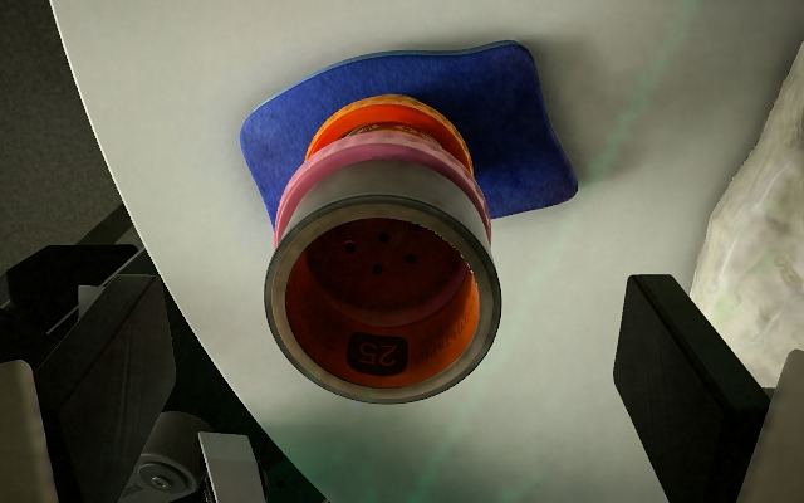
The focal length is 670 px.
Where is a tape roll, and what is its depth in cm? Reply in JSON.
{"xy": [422, 359], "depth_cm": 14.5}
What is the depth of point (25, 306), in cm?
40.0
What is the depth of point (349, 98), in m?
0.237
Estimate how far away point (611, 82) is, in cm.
24.9
